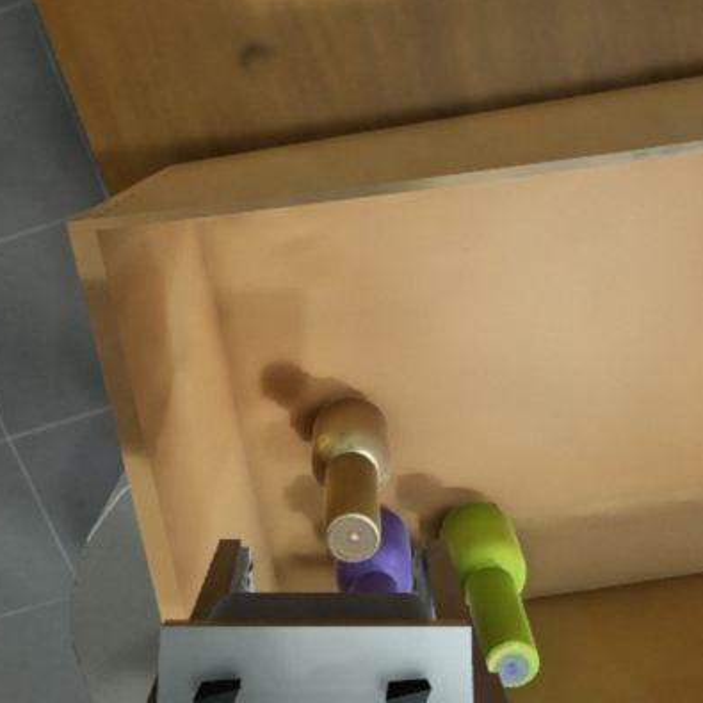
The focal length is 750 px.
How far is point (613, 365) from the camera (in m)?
0.307
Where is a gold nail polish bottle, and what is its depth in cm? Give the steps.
Pixel: (339, 415)
Edges: (311, 443), (391, 443)
Apparent size = 391 - 311 = 80 px
True size ~ 3.0 cm
Depth = focal length * true size / apparent size = 750 * 3.0 / 80 = 28.1 cm
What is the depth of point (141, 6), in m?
0.278
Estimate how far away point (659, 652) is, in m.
0.294
